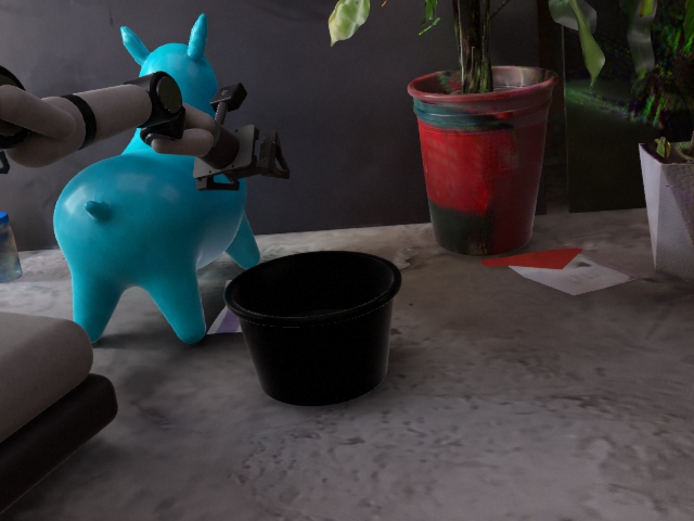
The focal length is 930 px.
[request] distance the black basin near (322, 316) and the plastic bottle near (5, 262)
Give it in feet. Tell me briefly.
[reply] approx 3.0 feet
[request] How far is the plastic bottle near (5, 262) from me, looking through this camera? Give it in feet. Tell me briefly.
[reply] Close to 6.0 feet.
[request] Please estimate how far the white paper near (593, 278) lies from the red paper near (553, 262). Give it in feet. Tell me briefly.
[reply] Around 0.3 feet.
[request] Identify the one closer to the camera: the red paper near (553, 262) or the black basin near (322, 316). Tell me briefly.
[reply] Should be the black basin.
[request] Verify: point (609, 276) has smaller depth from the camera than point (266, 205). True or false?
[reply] True
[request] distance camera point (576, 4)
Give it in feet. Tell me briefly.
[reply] Approximately 4.8 feet.
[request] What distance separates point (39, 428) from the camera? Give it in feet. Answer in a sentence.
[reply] Its depth is about 3.5 feet.
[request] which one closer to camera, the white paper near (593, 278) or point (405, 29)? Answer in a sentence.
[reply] The white paper near (593, 278) is nearer.
